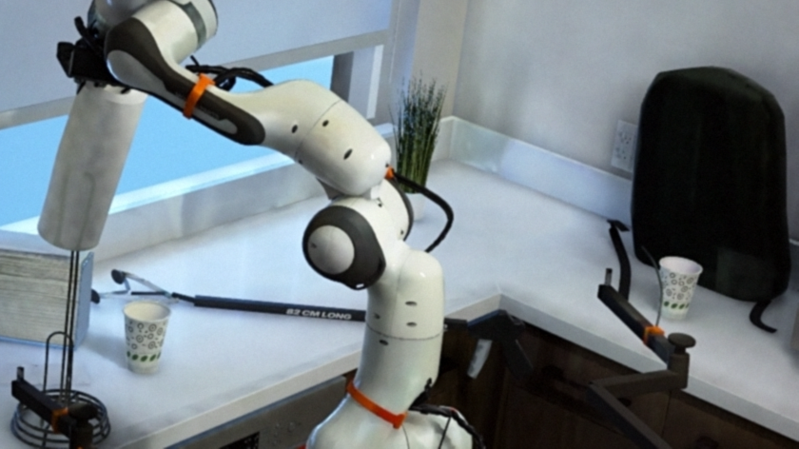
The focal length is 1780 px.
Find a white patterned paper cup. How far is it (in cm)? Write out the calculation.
Position in the image: (151, 327)
Opposite edges: (146, 300), (146, 373)
Size in the image = 373 − 300 = 73 px
True size ≈ 13.4 cm
Distance from the camera = focal length × true size / size in the image = 1780 × 13.4 / 73 = 326.7 cm
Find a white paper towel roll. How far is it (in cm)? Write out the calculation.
Position in the image: (70, 194)
Opposite edges: (56, 155), (120, 176)
Size in the image = √((120 − 56)² + (176 − 155)²) = 67 px
True size ≈ 10.7 cm
Distance from the camera = focal length × true size / size in the image = 1780 × 10.7 / 67 = 284.3 cm
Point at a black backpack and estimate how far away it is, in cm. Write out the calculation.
Position in the image: (729, 199)
Opposite edges: (703, 66), (712, 290)
Size in the image = √((712 − 703)² + (290 − 66)²) = 224 px
True size ≈ 48.8 cm
Distance from the camera = focal length × true size / size in the image = 1780 × 48.8 / 224 = 387.8 cm
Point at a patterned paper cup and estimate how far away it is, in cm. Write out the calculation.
Position in the image: (675, 276)
Opposite edges: (680, 258), (680, 320)
Size in the image = 320 − 258 = 62 px
True size ≈ 13.2 cm
Distance from the camera = focal length × true size / size in the image = 1780 × 13.2 / 62 = 379.0 cm
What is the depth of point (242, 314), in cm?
351.2
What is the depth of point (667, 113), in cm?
388.0
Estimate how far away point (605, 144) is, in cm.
422.9
